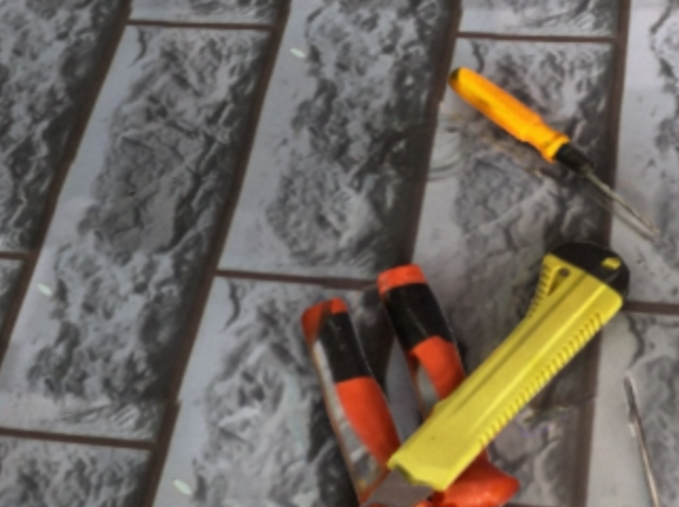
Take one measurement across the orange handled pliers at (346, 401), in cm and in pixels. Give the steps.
Real size ≈ 2.5 cm
Opposite edges: (326, 409), (380, 390)
Size in the image = √((380 - 326)² + (409 - 390)²) = 57 px
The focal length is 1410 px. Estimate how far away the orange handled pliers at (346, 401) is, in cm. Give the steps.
Depth = focal length × real size / size in the image = 1410 × 2.5 / 57 = 61.8 cm
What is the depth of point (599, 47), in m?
0.719
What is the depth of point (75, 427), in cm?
63.4
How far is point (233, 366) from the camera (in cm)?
64.1
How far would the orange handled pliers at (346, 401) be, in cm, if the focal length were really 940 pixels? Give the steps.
Depth = focal length × real size / size in the image = 940 × 2.5 / 57 = 41.2 cm
